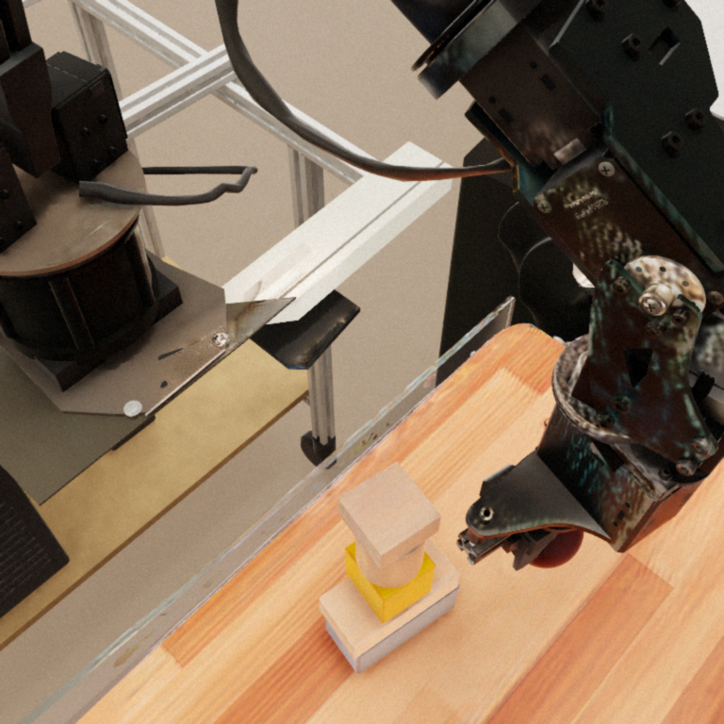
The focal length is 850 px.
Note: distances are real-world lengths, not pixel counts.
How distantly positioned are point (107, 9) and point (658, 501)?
0.685 m

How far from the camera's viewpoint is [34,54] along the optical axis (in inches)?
13.96

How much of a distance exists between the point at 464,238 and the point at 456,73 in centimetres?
58.4

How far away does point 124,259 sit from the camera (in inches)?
17.32

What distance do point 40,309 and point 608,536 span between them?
0.298 meters

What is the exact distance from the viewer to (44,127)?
0.384 metres

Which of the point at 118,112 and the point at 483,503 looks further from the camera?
the point at 118,112

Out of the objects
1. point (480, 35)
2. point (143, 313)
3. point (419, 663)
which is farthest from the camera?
point (143, 313)

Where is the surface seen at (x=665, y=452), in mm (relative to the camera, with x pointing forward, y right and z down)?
(241, 86, 26)

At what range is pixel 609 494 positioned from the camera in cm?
27.4

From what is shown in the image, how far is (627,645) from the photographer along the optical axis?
421 millimetres

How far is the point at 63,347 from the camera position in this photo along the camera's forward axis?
1.499ft

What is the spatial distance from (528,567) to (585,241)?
27.3 centimetres

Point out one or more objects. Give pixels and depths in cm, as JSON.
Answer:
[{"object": "rectangular building block", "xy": [368, 661], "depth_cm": 40.5}, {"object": "light wooden block", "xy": [370, 513], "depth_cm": 33.2}, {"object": "yellow block", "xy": [402, 598], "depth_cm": 37.1}]

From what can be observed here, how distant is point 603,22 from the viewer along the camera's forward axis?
0.192 metres

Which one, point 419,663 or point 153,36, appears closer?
point 419,663

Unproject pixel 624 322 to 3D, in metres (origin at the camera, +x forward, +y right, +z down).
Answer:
(0.215, 0.066, -0.010)

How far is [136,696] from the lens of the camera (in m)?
0.407
